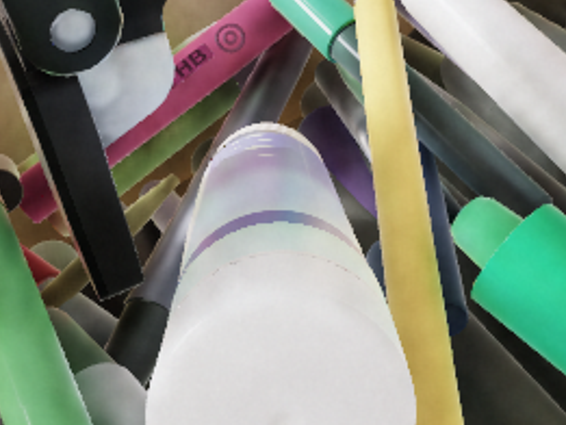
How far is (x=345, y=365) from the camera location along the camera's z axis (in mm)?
74

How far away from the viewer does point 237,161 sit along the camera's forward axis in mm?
131

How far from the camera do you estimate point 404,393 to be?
0.245 feet

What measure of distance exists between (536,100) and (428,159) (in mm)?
22

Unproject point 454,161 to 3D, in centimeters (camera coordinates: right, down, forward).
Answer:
(2.7, -0.8, 14.6)

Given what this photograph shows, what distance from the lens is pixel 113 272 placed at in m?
0.133

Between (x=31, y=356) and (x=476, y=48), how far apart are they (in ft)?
0.250

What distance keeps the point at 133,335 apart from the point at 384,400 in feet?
0.246

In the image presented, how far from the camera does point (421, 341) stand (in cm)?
10.8

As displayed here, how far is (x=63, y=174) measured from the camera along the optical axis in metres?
0.119

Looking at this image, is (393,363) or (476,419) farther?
(476,419)

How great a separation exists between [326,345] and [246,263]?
0.040ft

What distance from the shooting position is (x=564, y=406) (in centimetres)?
14.0

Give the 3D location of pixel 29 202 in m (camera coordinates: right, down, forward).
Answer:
(-0.045, -0.002, 0.171)

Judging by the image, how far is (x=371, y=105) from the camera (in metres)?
0.138

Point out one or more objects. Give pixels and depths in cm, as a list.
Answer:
- glue stick (254, 187): 11.1 cm
